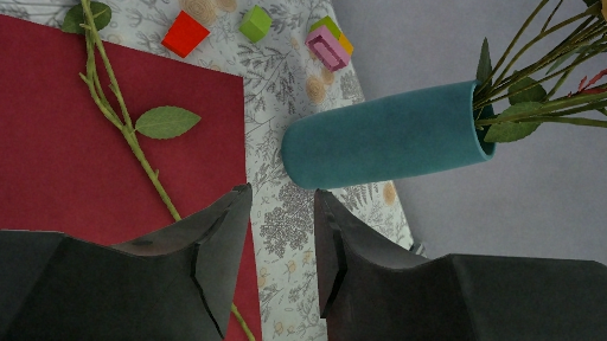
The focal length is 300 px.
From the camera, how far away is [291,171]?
365 mm

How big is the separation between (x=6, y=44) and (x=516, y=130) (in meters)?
0.40

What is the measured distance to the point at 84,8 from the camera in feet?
0.69

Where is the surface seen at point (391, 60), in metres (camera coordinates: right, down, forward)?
(0.146, -0.181, 0.493)

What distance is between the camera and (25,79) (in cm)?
21.3

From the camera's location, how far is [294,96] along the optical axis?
0.40m

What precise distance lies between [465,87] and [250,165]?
8.84 inches

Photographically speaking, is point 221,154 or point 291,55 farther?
point 291,55

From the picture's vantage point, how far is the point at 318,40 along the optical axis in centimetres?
41.6

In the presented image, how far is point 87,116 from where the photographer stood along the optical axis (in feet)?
0.78

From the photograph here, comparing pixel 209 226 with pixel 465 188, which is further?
pixel 465 188

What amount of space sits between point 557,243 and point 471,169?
0.16 m

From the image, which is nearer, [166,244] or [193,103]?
[166,244]

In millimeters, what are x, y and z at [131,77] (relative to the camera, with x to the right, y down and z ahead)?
(-151, -81, 261)

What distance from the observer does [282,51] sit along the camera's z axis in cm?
39.4

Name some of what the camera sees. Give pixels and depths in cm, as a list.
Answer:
- light green cube [259, 26]: 33.8 cm
- teal vase [352, 150]: 29.8 cm
- red block [183, 26]: 29.3 cm

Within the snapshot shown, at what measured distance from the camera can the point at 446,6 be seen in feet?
1.36

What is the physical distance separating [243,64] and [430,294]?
1.155ft
